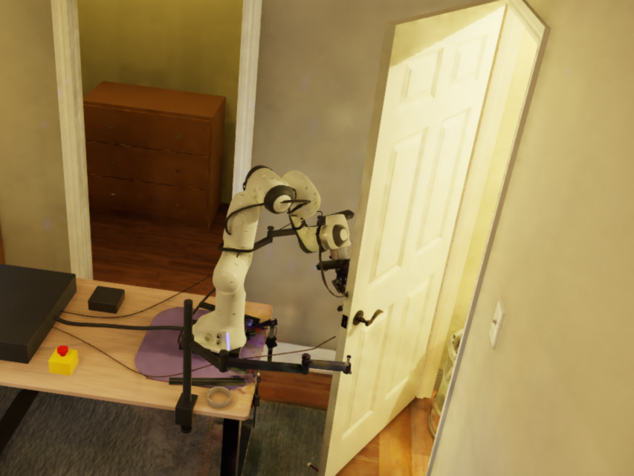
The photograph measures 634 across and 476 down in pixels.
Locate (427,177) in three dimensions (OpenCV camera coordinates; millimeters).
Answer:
(428, -236, 2765)

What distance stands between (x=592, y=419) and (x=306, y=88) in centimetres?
210.8

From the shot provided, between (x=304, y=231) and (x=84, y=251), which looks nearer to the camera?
(x=304, y=231)

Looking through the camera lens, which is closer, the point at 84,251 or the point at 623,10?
the point at 623,10

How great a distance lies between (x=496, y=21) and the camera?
2.73 m

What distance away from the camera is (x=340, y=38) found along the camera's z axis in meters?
2.96

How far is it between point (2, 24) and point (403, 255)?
6.585 feet

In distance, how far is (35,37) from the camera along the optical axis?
3069mm

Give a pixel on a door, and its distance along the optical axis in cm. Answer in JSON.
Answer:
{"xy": [407, 183], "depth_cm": 264.4}

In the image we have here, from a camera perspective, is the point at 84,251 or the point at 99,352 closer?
the point at 99,352

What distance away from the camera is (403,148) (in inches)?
98.67

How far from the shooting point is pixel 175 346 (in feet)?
8.88

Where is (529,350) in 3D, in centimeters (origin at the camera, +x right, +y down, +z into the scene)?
(51.5, 27.3, 172.8)

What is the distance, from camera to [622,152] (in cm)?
132.7

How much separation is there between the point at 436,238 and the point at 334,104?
73.9cm

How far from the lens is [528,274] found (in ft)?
5.99

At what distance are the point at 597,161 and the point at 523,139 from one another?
0.64 meters

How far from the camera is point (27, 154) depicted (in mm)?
3351
